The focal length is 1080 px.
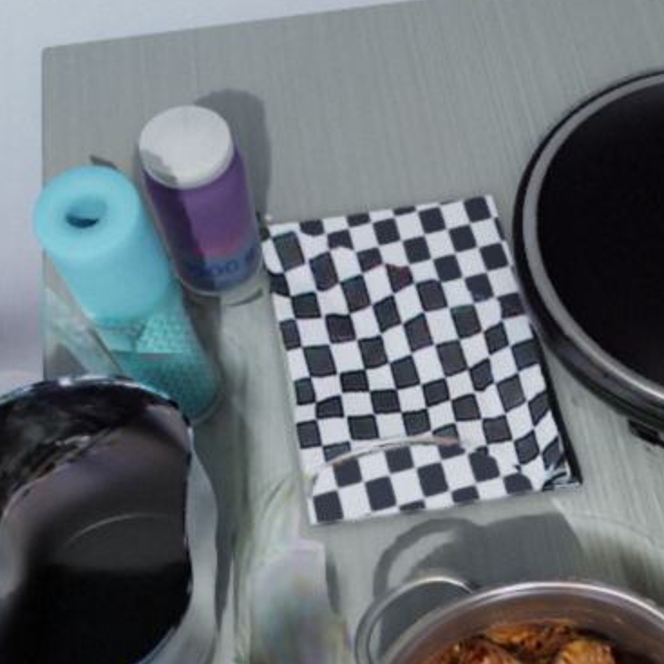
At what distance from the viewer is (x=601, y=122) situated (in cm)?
92.8

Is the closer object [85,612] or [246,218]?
[85,612]

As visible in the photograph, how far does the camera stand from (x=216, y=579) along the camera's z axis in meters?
0.825

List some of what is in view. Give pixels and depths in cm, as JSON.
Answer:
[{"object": "open grey container", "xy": [35, 603], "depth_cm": 80.2}]

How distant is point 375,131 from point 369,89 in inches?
2.08

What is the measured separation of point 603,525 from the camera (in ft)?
2.695

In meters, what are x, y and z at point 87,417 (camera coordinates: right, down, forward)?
(-0.165, 0.058, 0.741)

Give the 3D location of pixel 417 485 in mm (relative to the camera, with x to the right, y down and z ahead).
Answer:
(67, 121, 842)

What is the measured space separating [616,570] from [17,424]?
44.8 centimetres

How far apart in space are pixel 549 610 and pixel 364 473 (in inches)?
7.69

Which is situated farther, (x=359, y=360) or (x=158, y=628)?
(x=359, y=360)

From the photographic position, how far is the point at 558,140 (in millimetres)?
932

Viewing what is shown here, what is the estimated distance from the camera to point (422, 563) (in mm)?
818

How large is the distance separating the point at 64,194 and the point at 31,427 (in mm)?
160

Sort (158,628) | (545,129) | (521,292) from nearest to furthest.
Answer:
(158,628) → (521,292) → (545,129)

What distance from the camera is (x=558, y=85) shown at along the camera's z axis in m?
1.048

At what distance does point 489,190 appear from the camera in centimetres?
99.0

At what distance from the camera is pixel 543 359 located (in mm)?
890
